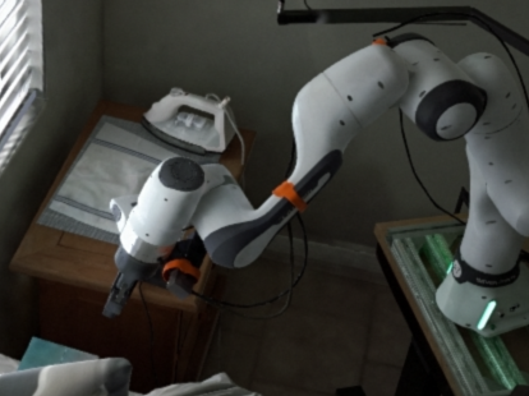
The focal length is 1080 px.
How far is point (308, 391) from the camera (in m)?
2.986
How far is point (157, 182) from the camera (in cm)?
162.6
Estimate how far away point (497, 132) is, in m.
1.787
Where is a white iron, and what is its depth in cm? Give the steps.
Pixel: (197, 141)
Edge pixels: (185, 151), (194, 94)
Size in the image = √((194 − 185)² + (151 − 94)²) = 58 px
Real size ≈ 14.4 cm
Distance from the camera = focal length × real size / size in the image = 1080 × 14.4 / 58 = 268.1 cm
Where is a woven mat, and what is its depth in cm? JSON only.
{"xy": [97, 233], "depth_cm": 245.5}
